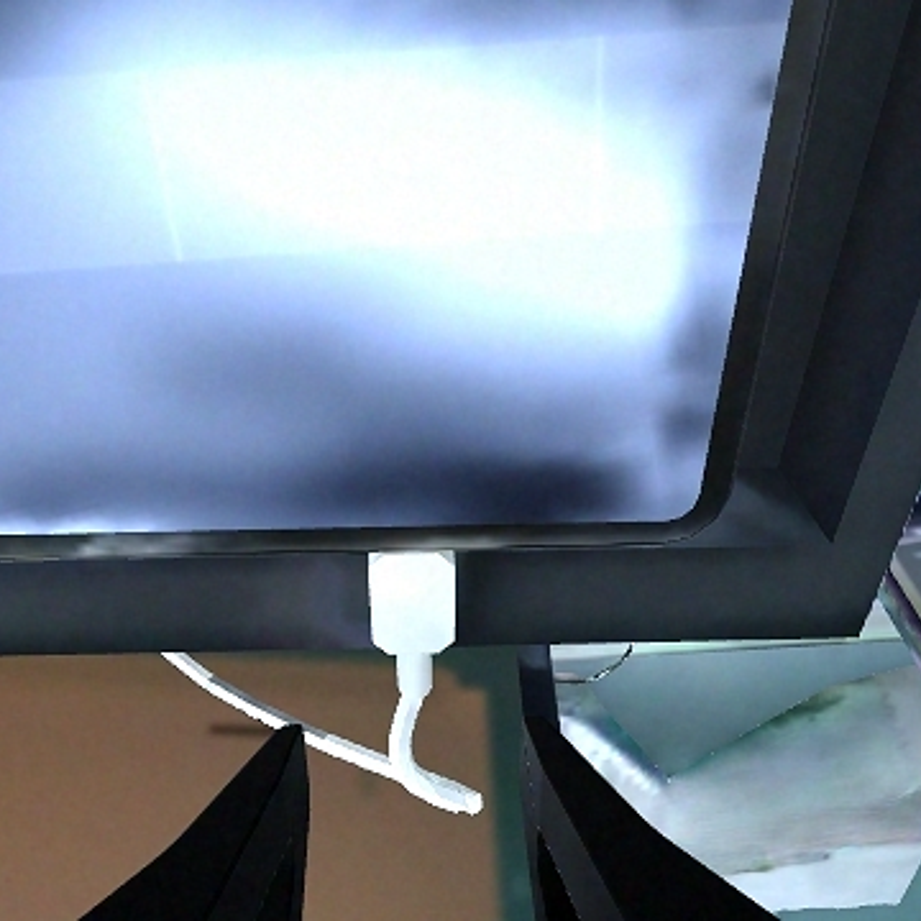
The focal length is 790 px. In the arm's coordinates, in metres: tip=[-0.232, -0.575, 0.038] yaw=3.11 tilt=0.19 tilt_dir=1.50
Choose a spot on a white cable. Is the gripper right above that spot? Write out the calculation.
White cable: pixel (397, 755)
Spot straight below the gripper: (412, 672)
Gap right in the image ~ -0.002 m
Gap up in the image ~ -0.019 m
Image right, in the arm's axes = (cos(yaw), sin(yaw)) = (cos(3.11), sin(3.11)) = (-1.000, 0.032)
Image up, in the arm's axes = (-sin(yaw), cos(yaw)) = (-0.032, -1.000)
Move = gap right * image right + gap up * image up = -0.002 * (-1.000, 0.032) + (-0.019) * (-0.032, -1.000) = (0.003, 0.019) m
Target = tip + move = (-0.232, -0.575) + (0.003, 0.019) = (-0.229, -0.556) m
Distance to move = sqrt(0.003**2 + 0.019**2) = 0.019 m
Lined up (within 0.02 m)? 0.019 < 0.02, so yes
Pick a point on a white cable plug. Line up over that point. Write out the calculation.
White cable plug: pixel (425, 607)
Spot straight below the gripper: (412, 672)
Gap right in the image ~ 0.003 m
Gap up in the image ~ 0.013 m
Image right, in the arm's axes = (cos(yaw), sin(yaw)) = (cos(3.11), sin(3.11)) = (-1.000, 0.032)
Image up, in the arm's axes = (-sin(yaw), cos(yaw)) = (-0.032, -1.000)
Move = gap right * image right + gap up * image up = 0.003 * (-1.000, 0.032) + 0.013 * (-0.032, -1.000) = (-0.003, -0.013) m
Target = tip + move = (-0.232, -0.575) + (-0.003, -0.013) = (-0.235, -0.588) m
Distance to move = sqrt((-0.003)**2 + (-0.013)**2) = 0.013 m
Already lined up (within 0.02 m)? 0.013 < 0.02, so yes
